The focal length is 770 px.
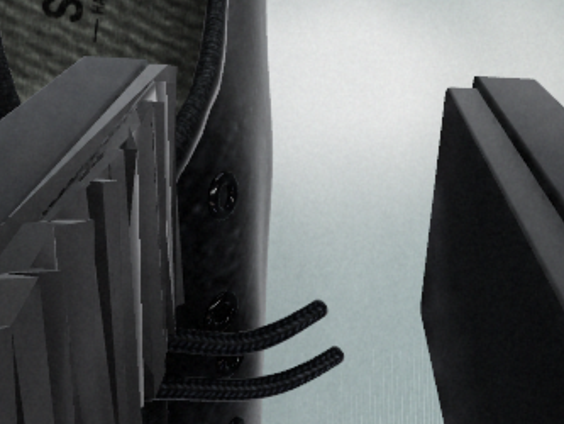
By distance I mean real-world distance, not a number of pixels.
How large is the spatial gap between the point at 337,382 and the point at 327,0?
0.120m

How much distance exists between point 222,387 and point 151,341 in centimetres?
5.9

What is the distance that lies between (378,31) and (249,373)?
0.445 ft

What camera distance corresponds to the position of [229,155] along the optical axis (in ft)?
0.402

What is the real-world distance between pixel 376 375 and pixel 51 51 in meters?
0.142

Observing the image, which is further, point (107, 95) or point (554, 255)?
point (107, 95)

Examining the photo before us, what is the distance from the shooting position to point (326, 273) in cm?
24.2

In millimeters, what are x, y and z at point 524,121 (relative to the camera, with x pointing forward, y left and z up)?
(64, -21, 8)

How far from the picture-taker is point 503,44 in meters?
0.264

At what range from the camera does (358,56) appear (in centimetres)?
24.3

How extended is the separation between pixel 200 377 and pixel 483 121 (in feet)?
0.258

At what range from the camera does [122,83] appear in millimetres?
70

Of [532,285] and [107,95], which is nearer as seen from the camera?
[532,285]

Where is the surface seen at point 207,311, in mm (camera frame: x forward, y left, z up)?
(128, 12, -16)

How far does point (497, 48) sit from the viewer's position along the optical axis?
26.3cm

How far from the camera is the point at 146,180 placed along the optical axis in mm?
67

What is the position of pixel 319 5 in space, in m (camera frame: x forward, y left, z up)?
(0.237, -0.012, 0.064)

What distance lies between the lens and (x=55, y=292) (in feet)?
0.138

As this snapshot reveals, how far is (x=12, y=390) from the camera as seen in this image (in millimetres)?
40

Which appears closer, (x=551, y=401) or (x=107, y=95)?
(x=551, y=401)
